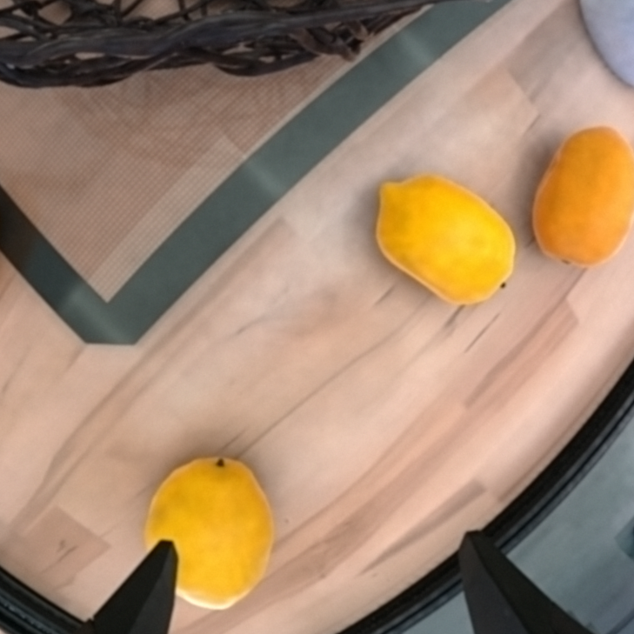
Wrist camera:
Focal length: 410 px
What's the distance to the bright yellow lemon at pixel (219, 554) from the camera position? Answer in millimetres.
158 mm.
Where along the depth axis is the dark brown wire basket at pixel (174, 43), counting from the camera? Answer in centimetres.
6 cm.
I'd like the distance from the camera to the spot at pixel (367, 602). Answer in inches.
10 in.
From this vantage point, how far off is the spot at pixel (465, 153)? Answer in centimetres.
19 cm.
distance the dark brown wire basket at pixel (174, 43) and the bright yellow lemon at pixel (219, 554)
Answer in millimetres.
184 mm.
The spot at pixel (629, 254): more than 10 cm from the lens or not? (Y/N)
Y.
